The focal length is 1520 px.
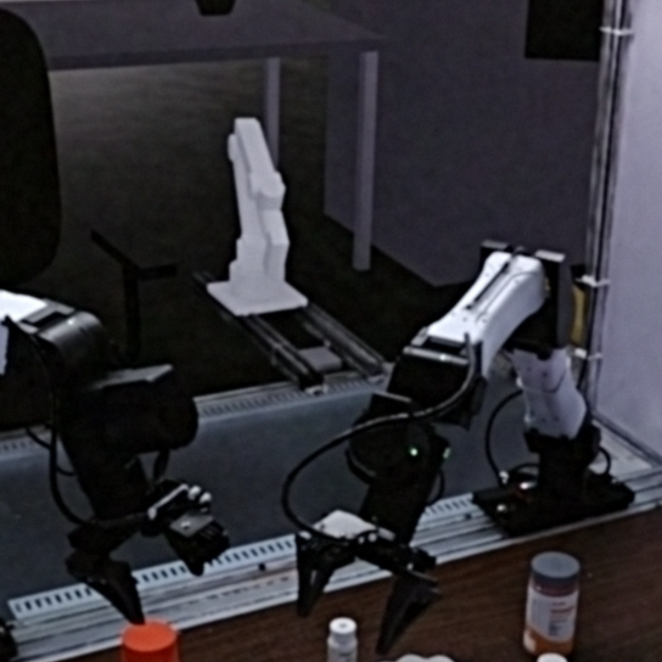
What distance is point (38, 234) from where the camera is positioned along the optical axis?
3131 millimetres

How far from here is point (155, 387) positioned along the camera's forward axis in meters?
1.318

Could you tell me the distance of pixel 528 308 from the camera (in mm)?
1579

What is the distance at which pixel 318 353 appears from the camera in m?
2.362

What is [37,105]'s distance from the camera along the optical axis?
3.077 m

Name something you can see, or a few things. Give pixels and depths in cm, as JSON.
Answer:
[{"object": "pill bottle", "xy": [547, 616], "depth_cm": 160.5}]

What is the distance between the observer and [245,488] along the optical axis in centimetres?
197.5

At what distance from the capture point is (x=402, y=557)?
1.391m

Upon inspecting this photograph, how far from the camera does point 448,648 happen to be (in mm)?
1652
